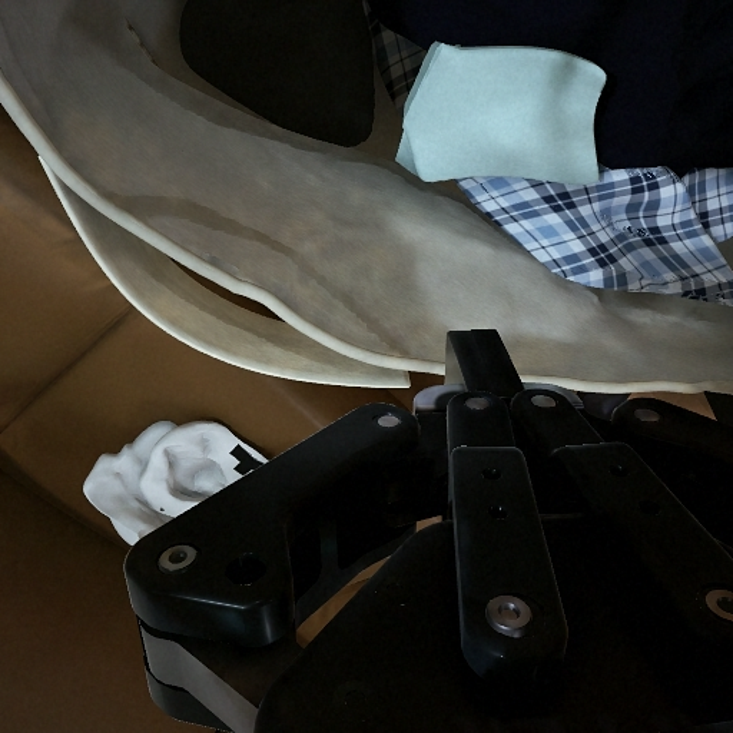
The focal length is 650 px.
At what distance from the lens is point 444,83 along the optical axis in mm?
357

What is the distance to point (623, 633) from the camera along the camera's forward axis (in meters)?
0.079

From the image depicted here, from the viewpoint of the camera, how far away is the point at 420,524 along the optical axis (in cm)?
94.5

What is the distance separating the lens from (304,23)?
0.443 meters

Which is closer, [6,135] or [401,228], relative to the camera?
[401,228]

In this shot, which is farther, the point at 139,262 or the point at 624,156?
the point at 624,156

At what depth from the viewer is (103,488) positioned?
85.6cm

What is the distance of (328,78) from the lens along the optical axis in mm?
456

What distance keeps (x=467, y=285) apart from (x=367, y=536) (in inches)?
8.95

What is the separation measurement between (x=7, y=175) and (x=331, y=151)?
43.0cm

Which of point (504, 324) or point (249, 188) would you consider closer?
point (249, 188)

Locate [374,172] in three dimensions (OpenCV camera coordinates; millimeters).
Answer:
(5, -121, 404)

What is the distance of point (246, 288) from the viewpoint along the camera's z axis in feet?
0.735

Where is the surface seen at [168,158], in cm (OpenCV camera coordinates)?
(-8.0, -8.4, 26.2)

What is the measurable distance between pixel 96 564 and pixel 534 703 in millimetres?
1139

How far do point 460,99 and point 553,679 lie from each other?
0.340 metres

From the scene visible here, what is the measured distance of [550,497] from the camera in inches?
4.37
